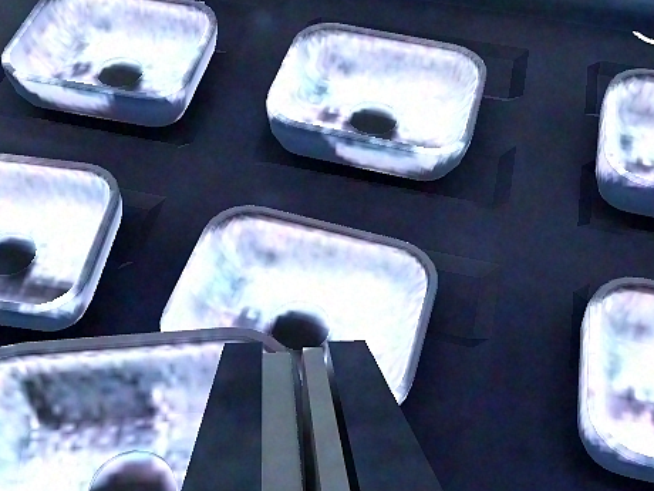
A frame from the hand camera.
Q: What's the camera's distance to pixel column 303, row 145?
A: 14.7 cm.
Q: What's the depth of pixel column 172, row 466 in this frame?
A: 8.0 cm.
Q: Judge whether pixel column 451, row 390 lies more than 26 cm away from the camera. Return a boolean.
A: False
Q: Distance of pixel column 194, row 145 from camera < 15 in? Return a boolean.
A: True
